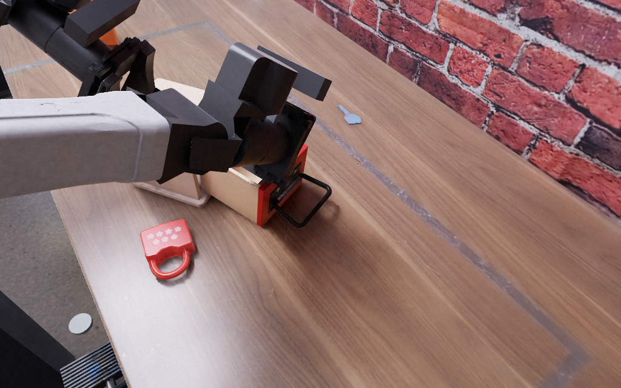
whether the spot at x=128, y=171 is farther from the viewer than the spot at x=97, y=219
Answer yes or no. -> no
Tell me if the red lock at x=174, y=241 is nearer to the camera than 50 inches. Answer yes or no. -> yes
Compute the depth of the spot at x=95, y=254 in camera coordinates. Report lengths in inches. -> 22.5
between the spot at x=516, y=313 and the spot at x=35, y=134 which is further from camera -> spot at x=516, y=313
distance from camera to the spot at x=26, y=209 (inches)? -> 66.0
